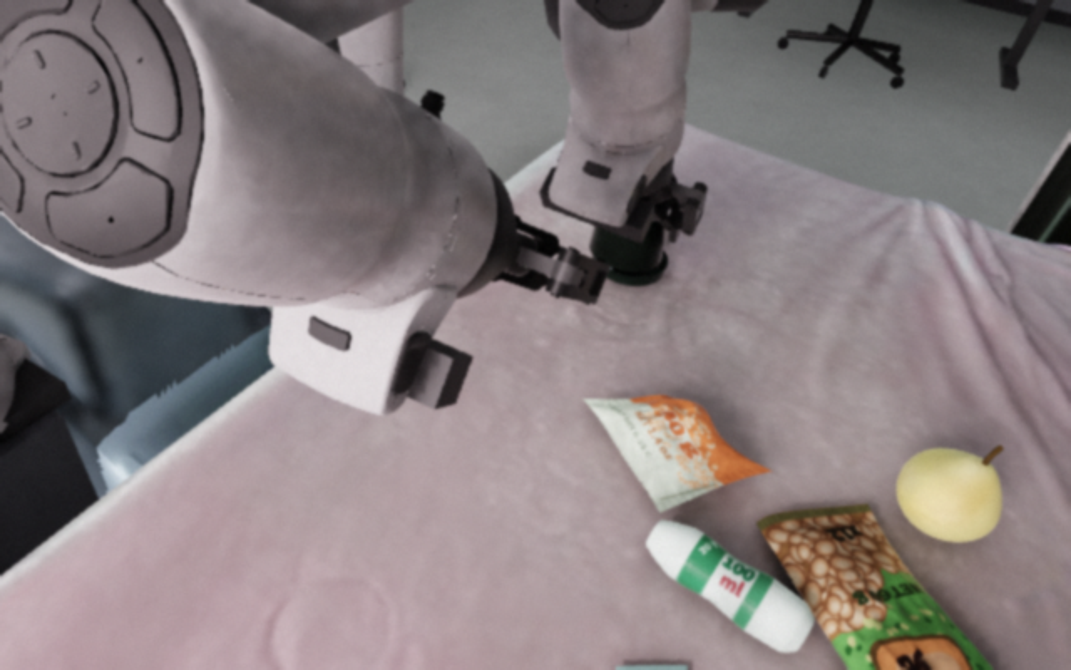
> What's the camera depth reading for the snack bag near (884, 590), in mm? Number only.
499
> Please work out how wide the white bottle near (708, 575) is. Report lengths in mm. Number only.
34
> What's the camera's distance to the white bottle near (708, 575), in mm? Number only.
486
